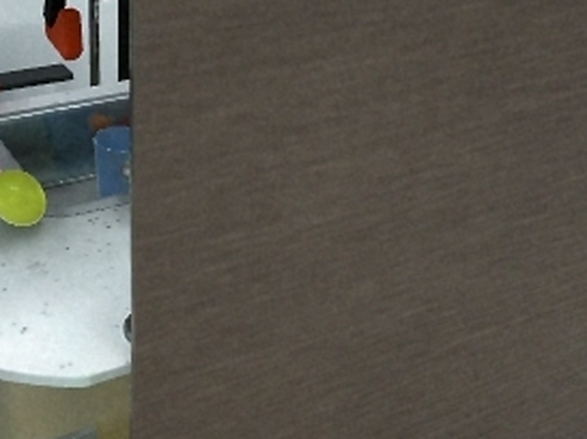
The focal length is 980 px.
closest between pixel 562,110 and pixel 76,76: pixel 562,110
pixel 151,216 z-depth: 55.9 centimeters
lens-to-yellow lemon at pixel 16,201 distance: 70.7 centimeters
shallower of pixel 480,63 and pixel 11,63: pixel 480,63
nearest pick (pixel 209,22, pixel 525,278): pixel 209,22
